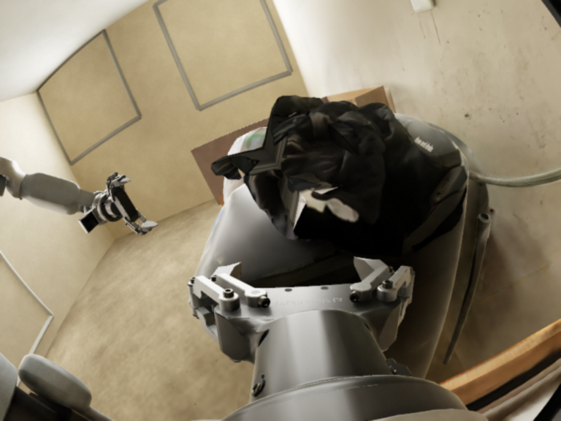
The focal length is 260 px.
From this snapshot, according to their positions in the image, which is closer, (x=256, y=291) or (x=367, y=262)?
(x=256, y=291)

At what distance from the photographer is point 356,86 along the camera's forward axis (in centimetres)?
108.9

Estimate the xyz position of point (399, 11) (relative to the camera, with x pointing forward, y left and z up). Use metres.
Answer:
(0.480, -0.309, 0.517)

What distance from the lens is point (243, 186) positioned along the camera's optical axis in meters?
0.713

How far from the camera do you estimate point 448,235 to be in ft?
1.010

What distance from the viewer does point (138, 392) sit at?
3.610ft

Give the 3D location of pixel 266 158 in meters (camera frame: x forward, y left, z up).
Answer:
(0.447, 0.025, 0.092)

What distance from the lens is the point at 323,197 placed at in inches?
10.84

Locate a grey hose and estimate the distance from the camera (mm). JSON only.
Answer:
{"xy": [548, 176], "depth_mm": 208}

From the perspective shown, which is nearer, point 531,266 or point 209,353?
point 531,266

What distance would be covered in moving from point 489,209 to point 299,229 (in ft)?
1.629

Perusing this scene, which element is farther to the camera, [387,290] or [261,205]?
[261,205]

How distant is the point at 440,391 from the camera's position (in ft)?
0.115

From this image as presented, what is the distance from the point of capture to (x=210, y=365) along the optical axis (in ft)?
3.881

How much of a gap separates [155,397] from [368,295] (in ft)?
5.113

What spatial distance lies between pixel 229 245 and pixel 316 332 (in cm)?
41.0

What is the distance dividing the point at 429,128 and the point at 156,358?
1.754 meters

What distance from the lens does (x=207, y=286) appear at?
12.9cm
